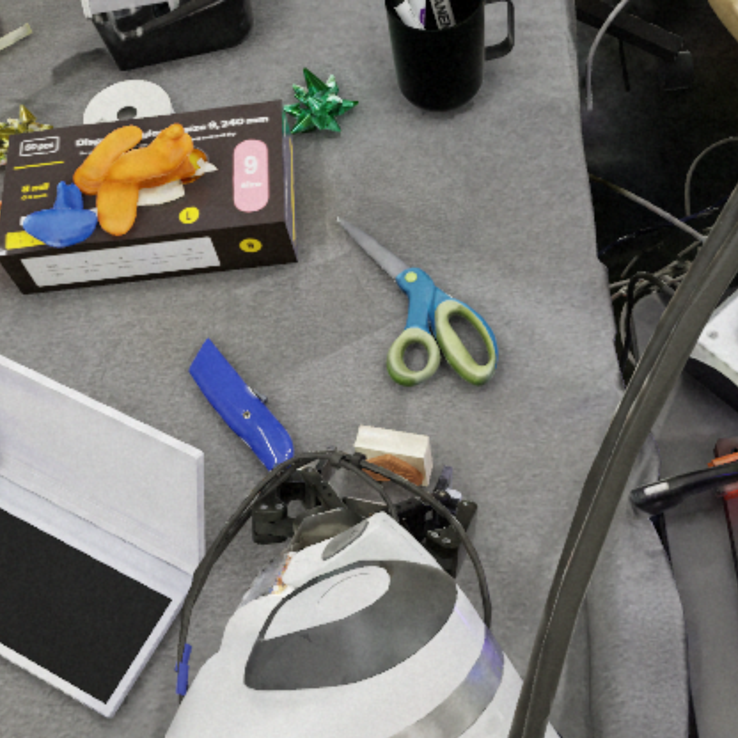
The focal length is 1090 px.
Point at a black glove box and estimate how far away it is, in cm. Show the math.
Position in the image: (236, 172)
Edges: (0, 215), (294, 180)
Size in pixels = √((294 - 0)² + (215 - 180)²) = 296 px
True size ≈ 24.5 cm
Distance from the camera = focal length · true size / size in pixels = 1090 · 24.5 / 296 = 90.2 cm
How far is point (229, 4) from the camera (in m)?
1.00
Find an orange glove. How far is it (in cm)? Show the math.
Position in the image: (109, 171)
Edges: (96, 202), (182, 126)
Size in pixels = √((182 - 96)² + (202 - 126)²) = 115 px
True size ≈ 9.7 cm
Distance from the camera = focal length · true size / size in pixels = 1090 · 9.7 / 115 = 91.9 cm
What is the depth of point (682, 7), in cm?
197.8
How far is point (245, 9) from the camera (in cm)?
101.8
